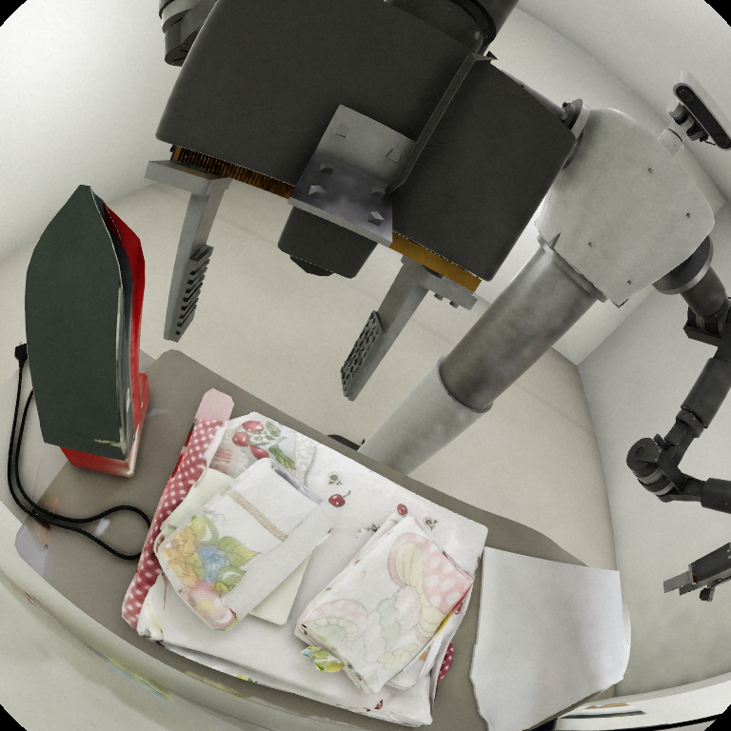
What distance is the folded towel at (232, 525) from the camera at, in cm? Round it. Reply in plain English. 30 centimeters.
What depth would a depth sensor at the camera report for the steam iron at (100, 409), in cm? Round it. Reply in plain English. It's roughly 26 centimeters from the lens.
How far away does the plain white sheet at (562, 634) sit from the point where this was shot, in cm? Round it. Reply in plain English. About 42 centimeters.
